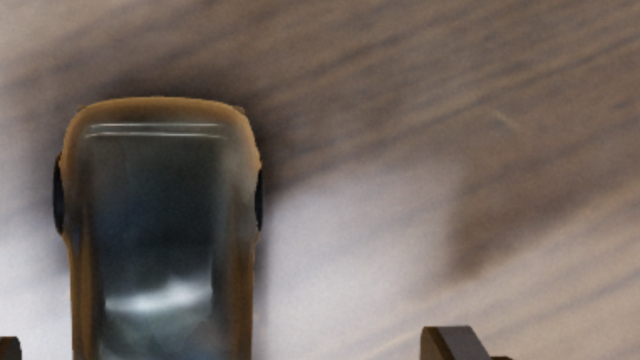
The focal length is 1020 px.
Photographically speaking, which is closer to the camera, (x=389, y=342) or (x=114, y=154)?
(x=114, y=154)

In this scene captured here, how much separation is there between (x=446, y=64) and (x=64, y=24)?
68 mm

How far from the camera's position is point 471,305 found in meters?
0.195

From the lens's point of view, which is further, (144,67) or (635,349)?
(635,349)

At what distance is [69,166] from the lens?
165 millimetres

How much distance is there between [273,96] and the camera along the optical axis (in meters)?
0.183

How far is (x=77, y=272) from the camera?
6.66 inches

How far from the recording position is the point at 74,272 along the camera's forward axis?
17.0cm

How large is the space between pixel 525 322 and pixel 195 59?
81 millimetres

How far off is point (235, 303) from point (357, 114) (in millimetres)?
41

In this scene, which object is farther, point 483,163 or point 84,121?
point 483,163

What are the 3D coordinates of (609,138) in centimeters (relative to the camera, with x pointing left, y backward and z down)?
(-5.4, -19.1, -0.8)

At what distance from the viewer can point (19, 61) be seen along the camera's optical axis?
17.6 cm

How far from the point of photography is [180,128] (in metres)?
0.164

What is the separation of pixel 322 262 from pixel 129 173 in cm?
4.4

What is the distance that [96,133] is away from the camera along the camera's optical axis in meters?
0.163

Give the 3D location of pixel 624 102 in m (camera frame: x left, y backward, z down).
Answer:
(-0.057, -0.190, -0.014)
